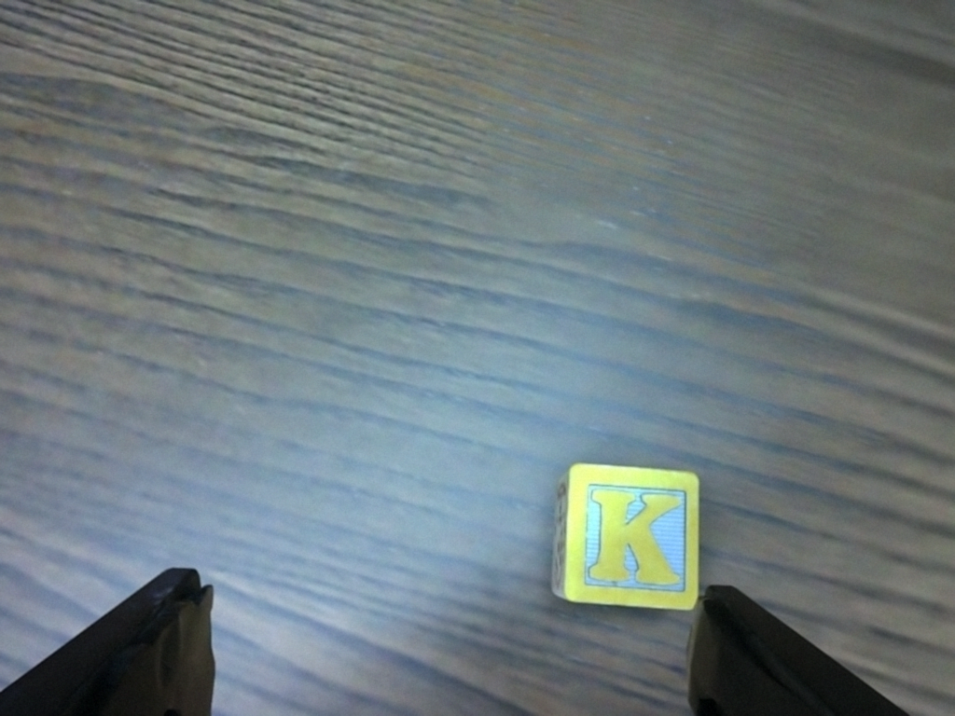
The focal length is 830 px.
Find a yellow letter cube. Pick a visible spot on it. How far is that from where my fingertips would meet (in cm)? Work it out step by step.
Where the fingertips would meet: pixel (450, 619), depth ≈ 9.9 cm
Yellow letter cube: pixel (605, 549), depth ≈ 18.3 cm
Ahead = object depth - fingertip depth = 18.3 - 9.9 = 8.4 cm
Right of the fingertips ≈ 3.1 cm
Down from the fingertips ≈ 1.1 cm
Straight-line distance = √(ahead² + right² + down²) = √(8.4² + 3.1² + 1.1²) = 9.0 cm
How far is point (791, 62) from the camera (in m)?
0.247
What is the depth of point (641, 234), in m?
0.233
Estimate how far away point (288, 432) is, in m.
0.219
